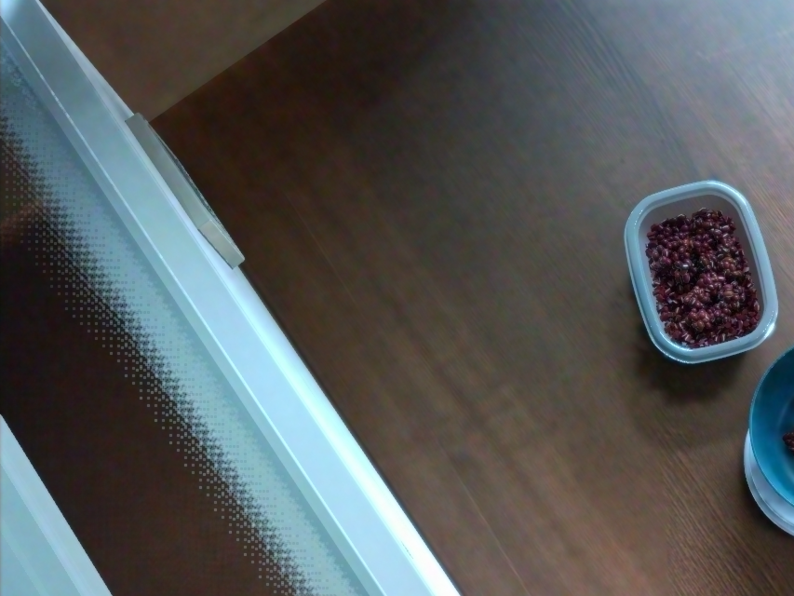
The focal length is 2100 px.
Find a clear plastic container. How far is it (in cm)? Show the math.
Pixel: (634, 232)
Edge pixels: (677, 187), (724, 357)
Apparent size = √((724 - 677)² + (357 - 187)²) = 176 px
Real size ≈ 16.2 cm
Depth = focal length × real size / apparent size = 2100 × 16.2 / 176 = 193.3 cm
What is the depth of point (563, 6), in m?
2.039
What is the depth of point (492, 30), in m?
2.043
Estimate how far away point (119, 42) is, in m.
1.889
